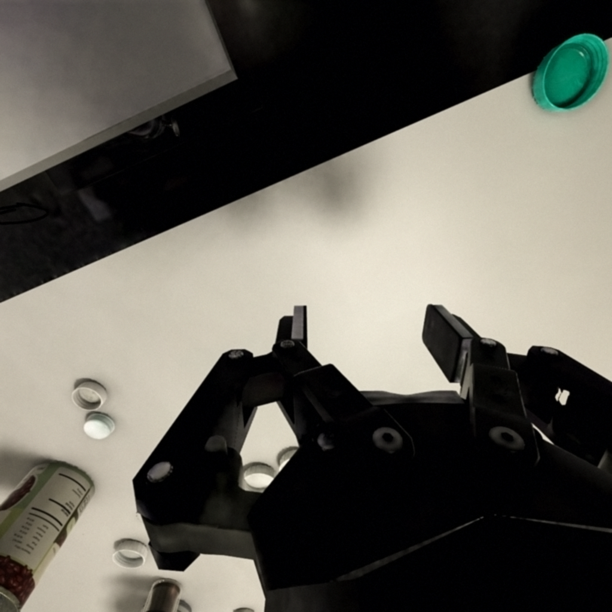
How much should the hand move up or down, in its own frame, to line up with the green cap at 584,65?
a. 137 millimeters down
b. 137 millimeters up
b
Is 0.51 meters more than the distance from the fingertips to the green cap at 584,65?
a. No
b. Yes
b
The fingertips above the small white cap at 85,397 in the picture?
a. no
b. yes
b
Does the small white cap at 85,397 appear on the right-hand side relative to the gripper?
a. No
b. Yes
a
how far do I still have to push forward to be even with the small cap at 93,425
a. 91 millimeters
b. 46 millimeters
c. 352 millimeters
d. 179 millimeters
a
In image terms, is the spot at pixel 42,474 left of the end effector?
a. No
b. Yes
b
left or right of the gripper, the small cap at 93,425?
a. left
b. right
a
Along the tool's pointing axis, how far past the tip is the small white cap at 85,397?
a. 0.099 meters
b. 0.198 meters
a
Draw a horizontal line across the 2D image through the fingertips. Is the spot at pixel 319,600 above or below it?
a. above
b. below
b
